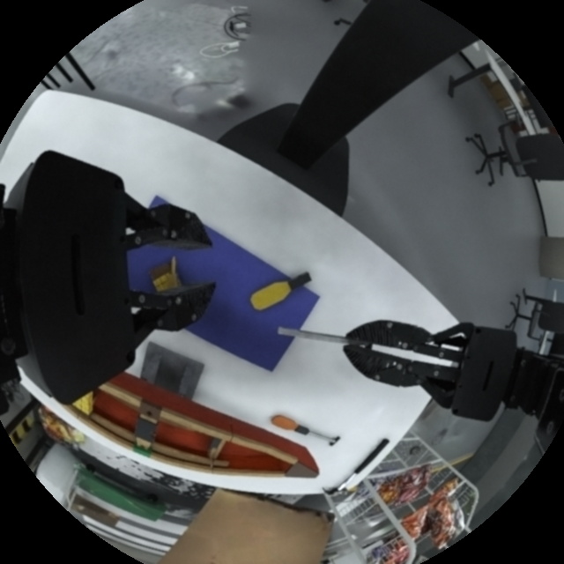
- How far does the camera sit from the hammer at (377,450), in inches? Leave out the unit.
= 15.3
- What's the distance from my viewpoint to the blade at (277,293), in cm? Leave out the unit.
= 27.5
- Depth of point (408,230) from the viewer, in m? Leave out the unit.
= 1.214
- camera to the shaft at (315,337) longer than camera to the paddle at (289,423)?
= no
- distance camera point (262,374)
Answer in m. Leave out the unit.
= 0.297
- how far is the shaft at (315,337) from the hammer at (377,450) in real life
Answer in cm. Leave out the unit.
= 44.9
